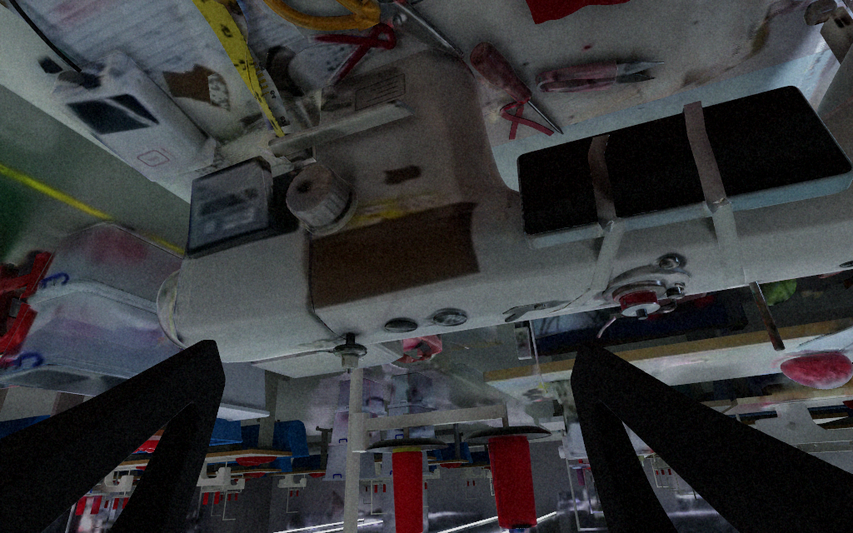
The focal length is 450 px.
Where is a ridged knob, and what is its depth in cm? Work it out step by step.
Position in the image: (326, 208)
Endpoints: (296, 176), (342, 219)
Size in pixels = sqrt((342 - 296)^2 + (219 - 176)^2) = 63 px
Actual size: about 4.5 cm
Distance from the camera = focal length * actual size / size in pixels = 450 * 4.5 / 63 = 32.1 cm
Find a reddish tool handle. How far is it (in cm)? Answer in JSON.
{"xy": [496, 76], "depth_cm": 36.6}
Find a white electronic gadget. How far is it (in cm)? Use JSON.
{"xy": [106, 106], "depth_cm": 36.1}
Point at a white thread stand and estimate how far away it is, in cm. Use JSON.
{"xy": [361, 427], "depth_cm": 62.0}
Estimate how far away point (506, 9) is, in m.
0.338
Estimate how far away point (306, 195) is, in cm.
31.1
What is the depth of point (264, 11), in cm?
33.0
